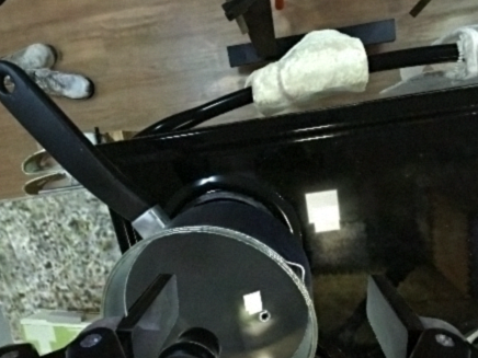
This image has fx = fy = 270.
Only counting the approach direction, the saucepan @ <100, 176> is forward of the fingertip plane by 4.4 inches.
Right now, the pale yellow towel @ <345, 67> is 12.3 inches from the gripper tips.
For a straight-on approach to the saucepan @ <100, 176>, shift the end effector 6.1 inches left and 1.4 inches up.
The left/right displacement of the point at <434, 212> relative to the tool tip is 7.7 inches right.
